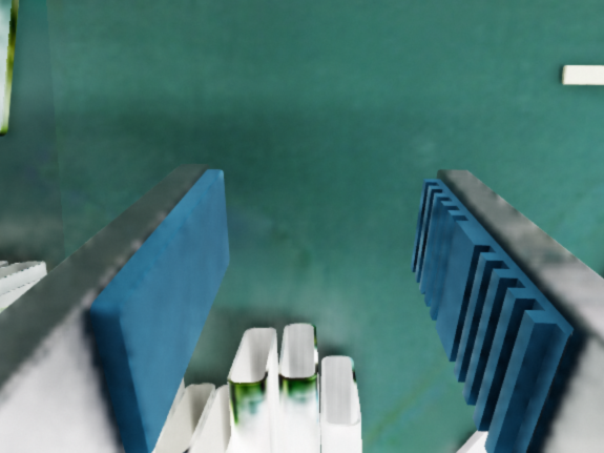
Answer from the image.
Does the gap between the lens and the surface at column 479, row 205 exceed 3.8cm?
yep

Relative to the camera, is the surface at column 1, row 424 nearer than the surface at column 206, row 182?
yep

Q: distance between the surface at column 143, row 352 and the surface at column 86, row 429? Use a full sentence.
The surface at column 143, row 352 and the surface at column 86, row 429 sit about 0.9cm from each other.

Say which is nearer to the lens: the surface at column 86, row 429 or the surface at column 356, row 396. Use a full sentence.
From the camera's viewpoint, the closer of the surface at column 86, row 429 and the surface at column 356, row 396 is the surface at column 86, row 429.

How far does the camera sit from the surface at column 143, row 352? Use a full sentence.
Measured from the camera, the surface at column 143, row 352 is 4.4cm away.

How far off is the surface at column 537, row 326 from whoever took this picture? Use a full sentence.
From the lens, the surface at column 537, row 326 is about 3.8cm away.

